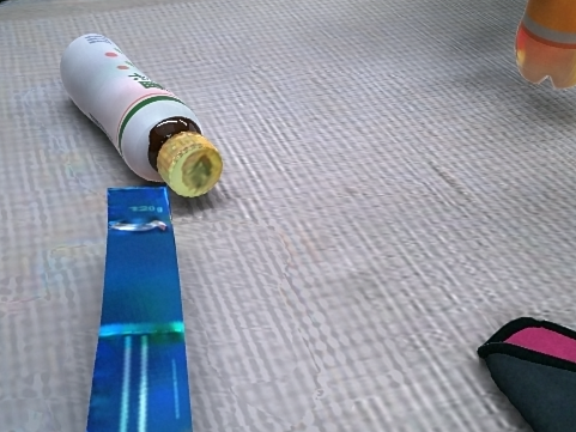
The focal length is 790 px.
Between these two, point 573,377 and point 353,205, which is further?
point 353,205

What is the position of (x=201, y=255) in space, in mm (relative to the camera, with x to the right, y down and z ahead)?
(-55, 25, 499)

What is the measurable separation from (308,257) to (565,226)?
175 mm

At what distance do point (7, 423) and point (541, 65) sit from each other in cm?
47.0

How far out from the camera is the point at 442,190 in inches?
22.33

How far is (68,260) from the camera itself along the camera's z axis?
0.494 meters

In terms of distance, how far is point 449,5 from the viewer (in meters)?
0.901

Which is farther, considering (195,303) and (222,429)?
(195,303)

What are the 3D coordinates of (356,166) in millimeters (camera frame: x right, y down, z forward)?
(51, -37, 595)

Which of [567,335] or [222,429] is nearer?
[222,429]

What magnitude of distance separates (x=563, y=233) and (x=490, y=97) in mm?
209

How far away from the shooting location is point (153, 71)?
2.440 ft

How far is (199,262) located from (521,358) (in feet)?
0.667

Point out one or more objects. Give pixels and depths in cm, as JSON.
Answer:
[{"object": "blue box", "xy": [149, 302], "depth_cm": 38.0}, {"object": "orange drink bottle", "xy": [559, 42], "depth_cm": 60.9}, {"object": "white bottle", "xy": [107, 90], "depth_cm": 59.2}]

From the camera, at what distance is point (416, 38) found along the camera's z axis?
32.08 inches

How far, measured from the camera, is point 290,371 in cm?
41.4

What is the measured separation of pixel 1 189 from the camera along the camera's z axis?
1.849ft

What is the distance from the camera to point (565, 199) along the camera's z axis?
1.835 ft
